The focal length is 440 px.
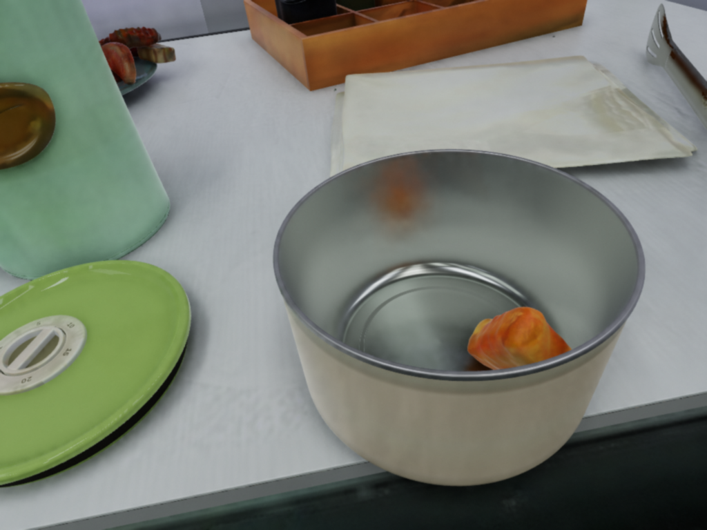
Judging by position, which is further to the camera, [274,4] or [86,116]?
[274,4]

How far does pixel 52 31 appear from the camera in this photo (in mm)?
204

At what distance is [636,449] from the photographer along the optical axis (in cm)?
16.5

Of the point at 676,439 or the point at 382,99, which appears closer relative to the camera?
the point at 676,439

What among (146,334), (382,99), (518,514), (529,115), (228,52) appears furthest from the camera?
(228,52)

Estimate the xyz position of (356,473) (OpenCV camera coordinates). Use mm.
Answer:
(1, 77, 164)

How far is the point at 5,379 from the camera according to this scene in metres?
0.186

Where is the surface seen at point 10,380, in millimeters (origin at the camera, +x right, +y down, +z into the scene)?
(-144, 48, 186)

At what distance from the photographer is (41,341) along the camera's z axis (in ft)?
0.652

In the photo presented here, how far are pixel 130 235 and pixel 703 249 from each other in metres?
0.312

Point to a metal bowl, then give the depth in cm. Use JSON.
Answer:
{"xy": [456, 238], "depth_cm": 20.8}

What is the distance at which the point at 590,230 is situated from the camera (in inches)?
6.22

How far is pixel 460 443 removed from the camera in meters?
0.125

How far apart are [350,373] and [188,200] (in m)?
0.234

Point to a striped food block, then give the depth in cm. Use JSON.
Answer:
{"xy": [157, 52], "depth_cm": 49.6}

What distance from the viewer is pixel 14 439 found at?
165mm

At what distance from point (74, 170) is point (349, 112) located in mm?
212

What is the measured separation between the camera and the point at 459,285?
0.209 metres

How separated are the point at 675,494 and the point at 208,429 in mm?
170
